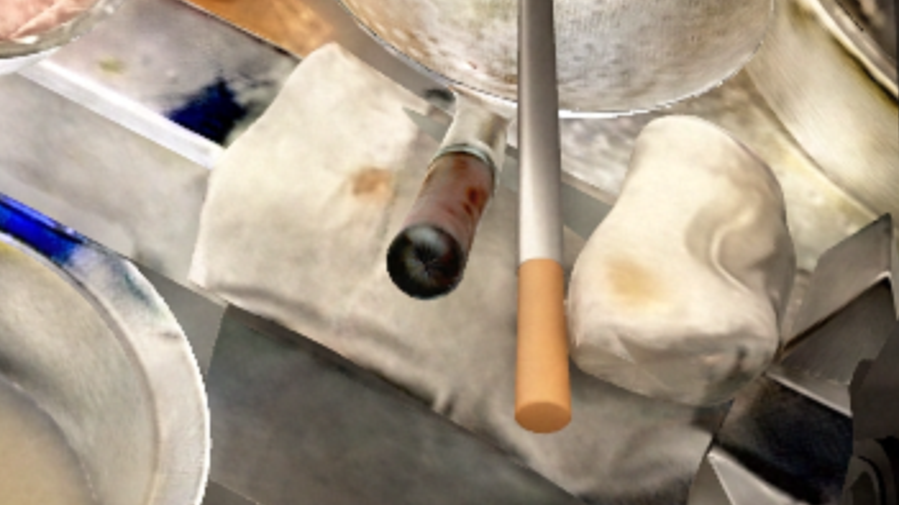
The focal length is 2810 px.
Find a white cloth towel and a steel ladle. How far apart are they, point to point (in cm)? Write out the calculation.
White cloth towel: pixel (656, 280), depth ≈ 115.1 cm
Steel ladle: pixel (546, 285), depth ≈ 117.7 cm
Gap across the image ≈ 4.3 cm
Depth gap = 117.7 - 115.1 = 2.6 cm
Straight-line distance = sqrt(gap across the image^2 + depth gap^2) = sqrt(4.3^2 + 2.6^2) = 5.0 cm
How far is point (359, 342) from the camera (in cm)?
122.4
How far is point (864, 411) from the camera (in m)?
0.862
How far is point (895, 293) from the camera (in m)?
1.155
